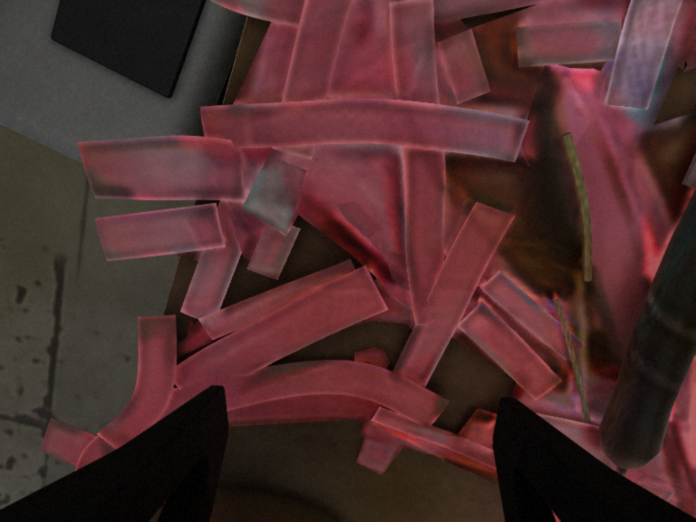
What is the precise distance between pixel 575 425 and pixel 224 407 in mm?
137

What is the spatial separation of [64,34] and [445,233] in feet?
1.96

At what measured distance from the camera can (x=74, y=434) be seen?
20.5cm

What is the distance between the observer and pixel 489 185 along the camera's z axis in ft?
0.53

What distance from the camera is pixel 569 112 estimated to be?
15.3 cm

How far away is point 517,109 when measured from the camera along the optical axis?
154 mm

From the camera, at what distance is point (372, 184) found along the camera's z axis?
0.16m

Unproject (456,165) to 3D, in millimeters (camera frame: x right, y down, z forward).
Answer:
(35, -31, 160)

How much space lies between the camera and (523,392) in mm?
189

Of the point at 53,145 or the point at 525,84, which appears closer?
the point at 525,84

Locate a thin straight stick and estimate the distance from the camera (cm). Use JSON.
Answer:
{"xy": [563, 321], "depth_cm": 17.1}

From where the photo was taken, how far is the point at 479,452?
197 mm

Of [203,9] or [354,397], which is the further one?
[203,9]

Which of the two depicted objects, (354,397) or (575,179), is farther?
(354,397)

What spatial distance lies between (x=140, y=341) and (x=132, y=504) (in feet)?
0.39

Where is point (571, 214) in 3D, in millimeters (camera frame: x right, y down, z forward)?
(75, -16, 165)

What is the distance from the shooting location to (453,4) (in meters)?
0.14

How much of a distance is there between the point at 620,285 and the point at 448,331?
2.44 inches
